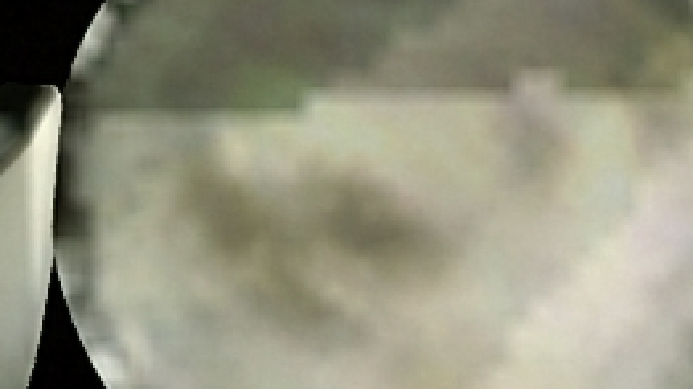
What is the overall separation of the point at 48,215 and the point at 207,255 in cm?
1.2

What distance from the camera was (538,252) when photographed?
0.108 m

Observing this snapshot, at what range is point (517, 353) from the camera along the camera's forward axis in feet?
0.347

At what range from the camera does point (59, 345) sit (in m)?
0.159

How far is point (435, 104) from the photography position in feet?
0.360

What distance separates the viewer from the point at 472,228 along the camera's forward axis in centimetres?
10.8

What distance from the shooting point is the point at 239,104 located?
108mm

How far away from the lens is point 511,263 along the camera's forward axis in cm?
10.7

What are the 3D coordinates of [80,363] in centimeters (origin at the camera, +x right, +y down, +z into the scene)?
(-3.0, 1.9, 15.9)

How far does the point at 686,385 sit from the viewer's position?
4.18 inches

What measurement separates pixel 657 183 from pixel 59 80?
8.2 cm

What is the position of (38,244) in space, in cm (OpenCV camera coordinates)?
(-2.2, 0.4, 9.9)

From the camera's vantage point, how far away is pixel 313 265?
10.6cm

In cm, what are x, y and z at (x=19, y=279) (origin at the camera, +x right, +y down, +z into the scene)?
(-2.2, 0.6, 9.5)
